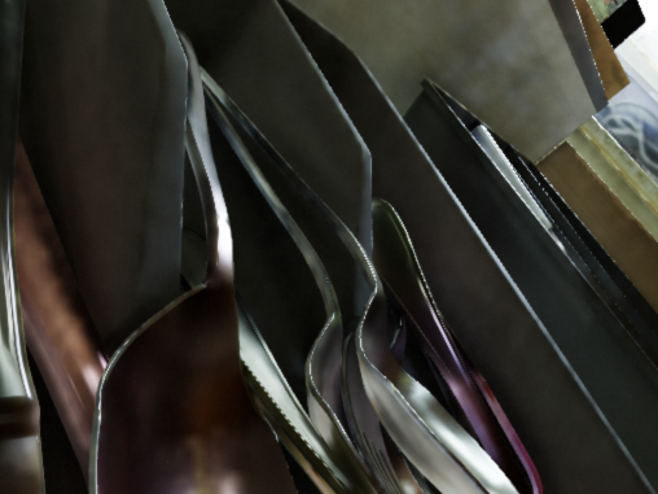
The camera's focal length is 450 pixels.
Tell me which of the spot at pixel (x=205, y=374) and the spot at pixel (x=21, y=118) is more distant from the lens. spot at pixel (x=21, y=118)
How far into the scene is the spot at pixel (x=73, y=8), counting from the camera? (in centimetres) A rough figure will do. 12
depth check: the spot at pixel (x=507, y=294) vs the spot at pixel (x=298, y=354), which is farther spot at pixel (x=507, y=294)
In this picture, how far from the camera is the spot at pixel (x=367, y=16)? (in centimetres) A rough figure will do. 27
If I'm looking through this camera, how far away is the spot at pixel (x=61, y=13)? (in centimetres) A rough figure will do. 13
